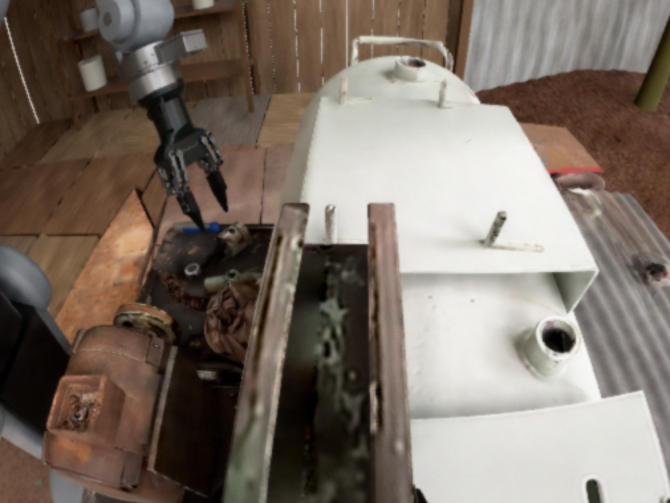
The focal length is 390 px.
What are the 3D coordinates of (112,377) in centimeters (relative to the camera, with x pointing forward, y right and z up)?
(37.2, -24.8, -14.3)

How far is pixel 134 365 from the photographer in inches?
15.48

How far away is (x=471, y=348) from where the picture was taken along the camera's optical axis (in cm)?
18.7

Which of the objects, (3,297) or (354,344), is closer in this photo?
(354,344)

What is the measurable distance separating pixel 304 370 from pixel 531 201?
0.641ft

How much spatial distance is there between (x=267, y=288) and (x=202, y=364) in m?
0.52

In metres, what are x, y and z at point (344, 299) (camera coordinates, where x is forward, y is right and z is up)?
(0.137, 0.003, -0.017)

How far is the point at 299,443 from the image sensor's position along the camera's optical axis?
0.10 meters

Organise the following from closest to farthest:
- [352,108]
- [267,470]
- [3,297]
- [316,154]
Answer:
[267,470], [316,154], [352,108], [3,297]

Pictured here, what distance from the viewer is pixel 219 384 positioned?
54.9 centimetres

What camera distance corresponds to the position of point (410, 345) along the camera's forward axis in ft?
0.63

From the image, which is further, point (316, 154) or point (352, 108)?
point (352, 108)

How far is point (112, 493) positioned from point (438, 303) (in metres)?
0.41

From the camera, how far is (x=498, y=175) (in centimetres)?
25.5

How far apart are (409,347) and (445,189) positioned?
0.11m

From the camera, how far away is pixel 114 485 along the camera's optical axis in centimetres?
30.9

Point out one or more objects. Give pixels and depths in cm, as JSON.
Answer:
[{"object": "rusty electric motor", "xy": [151, 461], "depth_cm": 31.4}]

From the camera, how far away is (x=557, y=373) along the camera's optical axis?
0.583 feet
